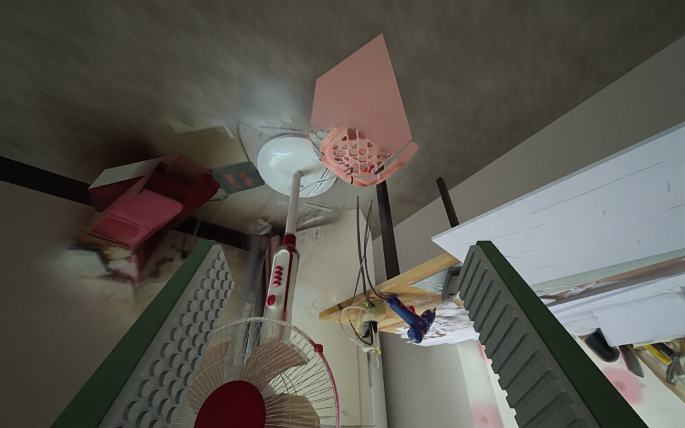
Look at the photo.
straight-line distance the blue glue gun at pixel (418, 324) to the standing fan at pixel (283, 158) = 822 mm.
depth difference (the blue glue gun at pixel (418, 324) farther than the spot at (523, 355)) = 488 mm.
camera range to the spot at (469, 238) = 368 mm.
